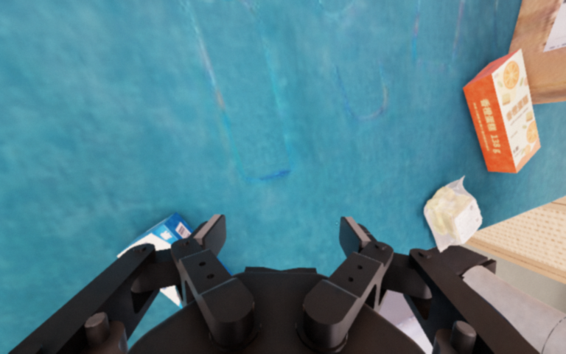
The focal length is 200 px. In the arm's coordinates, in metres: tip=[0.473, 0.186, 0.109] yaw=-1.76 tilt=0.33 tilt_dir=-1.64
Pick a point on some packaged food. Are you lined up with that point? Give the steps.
Packaged food: at (446, 226)
Where the gripper would land: (252, 185)
Offset right in the image ≈ 0.371 m
Offset up in the image ≈ -0.092 m
Image right, in the arm's axes = (cos(yaw), sin(yaw)) = (cos(-1.76), sin(-1.76)) = (-0.188, -0.982)
Image up, in the arm's axes = (-sin(yaw), cos(yaw)) = (0.982, -0.188)
Move = offset right * image right + offset up * image up = 0.371 * (-0.188, -0.982) + (-0.092) * (0.982, -0.188) = (-0.160, -0.347) m
New position = tip + move = (0.473, 0.186) + (-0.160, -0.347) = (0.313, -0.161) m
Length of the move = sqrt((-0.160)^2 + (-0.347)^2) = 0.382 m
Lined up (within 0.02 m)? 0.382 >= 0.02, so no
